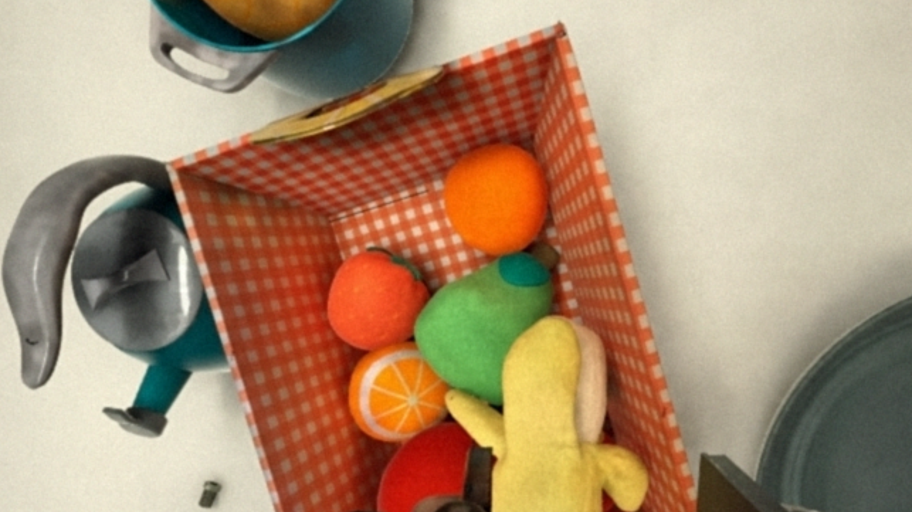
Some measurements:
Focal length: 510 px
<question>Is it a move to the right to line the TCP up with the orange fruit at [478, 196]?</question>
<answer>No.</answer>
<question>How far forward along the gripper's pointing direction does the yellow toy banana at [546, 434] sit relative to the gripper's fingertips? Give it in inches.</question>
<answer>1.6 in.</answer>
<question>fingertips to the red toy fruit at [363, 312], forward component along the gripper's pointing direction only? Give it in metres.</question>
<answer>0.100 m.</answer>
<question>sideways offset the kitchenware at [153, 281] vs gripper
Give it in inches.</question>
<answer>7.7 in to the left.</answer>
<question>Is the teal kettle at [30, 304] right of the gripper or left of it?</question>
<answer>Left.</answer>
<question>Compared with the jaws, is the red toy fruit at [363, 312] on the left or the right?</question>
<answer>Left.</answer>
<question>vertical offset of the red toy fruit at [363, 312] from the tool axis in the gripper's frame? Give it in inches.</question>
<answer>1.5 in up.</answer>
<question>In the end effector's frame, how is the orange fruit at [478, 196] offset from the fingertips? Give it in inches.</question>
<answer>1.5 in to the left, then 3.8 in up, then 4.0 in forward.</answer>
